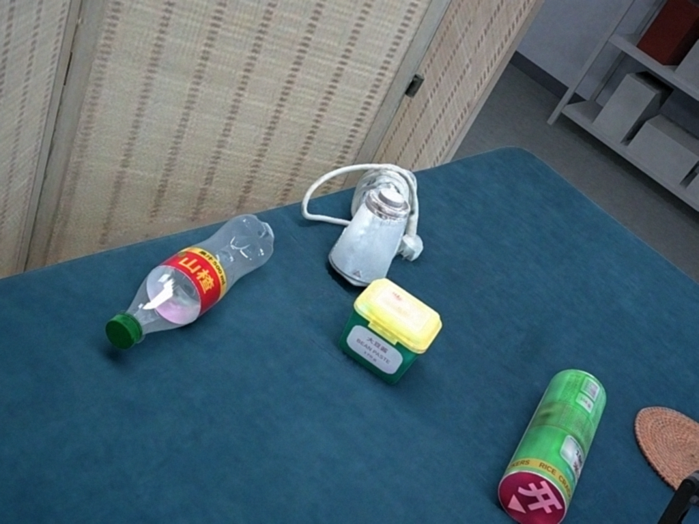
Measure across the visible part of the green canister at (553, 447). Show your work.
Physical size: about 6.5 cm
Edge pixels: (522, 436), (585, 459)
Size in the image = sqrt((585 - 522)^2 + (459 - 436)^2) = 67 px
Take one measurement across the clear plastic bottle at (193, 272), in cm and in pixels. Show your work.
Physical size: about 6.1 cm
Edge pixels: (178, 252), (216, 302)
Size in the image = sqrt((216 - 178)^2 + (302 - 252)^2) = 63 px
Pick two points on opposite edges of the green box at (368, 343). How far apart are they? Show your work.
Physical size: about 7.7 cm
Edge pixels: (345, 327), (406, 369)
Size in the image = sqrt((406 - 345)^2 + (369 - 327)^2) = 74 px
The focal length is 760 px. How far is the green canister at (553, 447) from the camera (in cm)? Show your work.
Depth = focal length * physical size / size in the image = 760 * 6.5 / 67 = 73.7 cm
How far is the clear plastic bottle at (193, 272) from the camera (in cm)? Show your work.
Depth = focal length * physical size / size in the image = 760 * 6.1 / 63 = 73.6 cm
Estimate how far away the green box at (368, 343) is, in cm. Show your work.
Depth = focal length * physical size / size in the image = 760 * 7.7 / 74 = 79.1 cm
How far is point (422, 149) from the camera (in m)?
2.025
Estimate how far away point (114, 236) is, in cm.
123.4
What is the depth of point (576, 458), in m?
0.744
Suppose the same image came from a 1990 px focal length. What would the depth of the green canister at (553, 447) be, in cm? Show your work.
Depth = focal length * physical size / size in the image = 1990 * 6.5 / 67 = 193.1 cm
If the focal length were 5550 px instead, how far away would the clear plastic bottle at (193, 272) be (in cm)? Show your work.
Depth = focal length * physical size / size in the image = 5550 * 6.1 / 63 = 537.4 cm
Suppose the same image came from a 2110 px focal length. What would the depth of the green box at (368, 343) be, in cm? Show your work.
Depth = focal length * physical size / size in the image = 2110 * 7.7 / 74 = 219.6 cm
